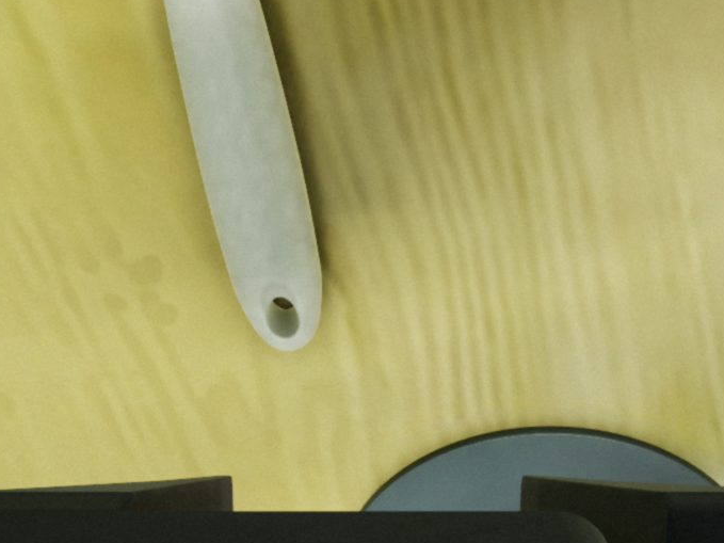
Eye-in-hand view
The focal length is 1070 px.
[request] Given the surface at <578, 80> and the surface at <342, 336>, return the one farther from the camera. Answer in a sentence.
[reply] Between the surface at <342, 336> and the surface at <578, 80>, the one that lies farther from the camera is the surface at <342, 336>.
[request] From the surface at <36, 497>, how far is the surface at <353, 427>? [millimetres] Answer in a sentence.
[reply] Taking depth into account, the surface at <36, 497> and the surface at <353, 427> are 223 mm apart.
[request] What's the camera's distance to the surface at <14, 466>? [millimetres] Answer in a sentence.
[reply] The camera sees the surface at <14, 466> at a depth of 355 mm.
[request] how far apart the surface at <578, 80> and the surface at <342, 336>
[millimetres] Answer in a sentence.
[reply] Going straight from the surface at <578, 80> to the surface at <342, 336> covers 101 mm.
